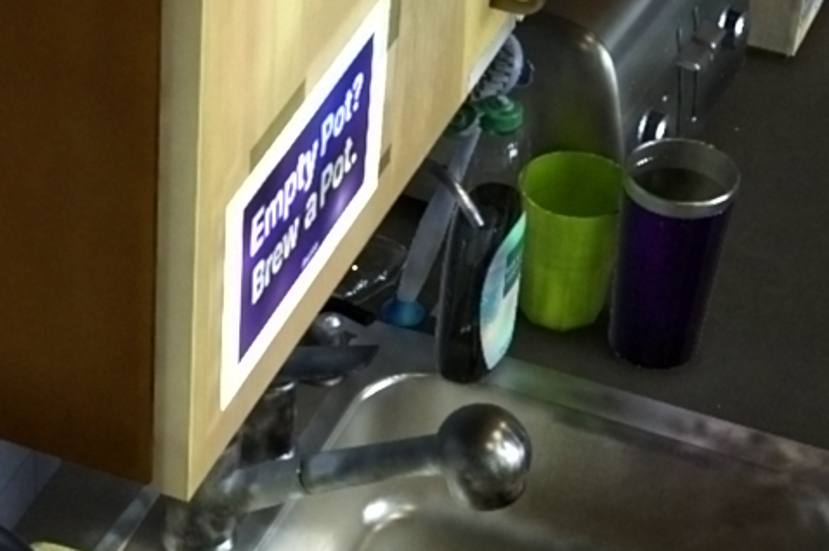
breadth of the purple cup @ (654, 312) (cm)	8
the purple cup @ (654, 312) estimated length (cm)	17
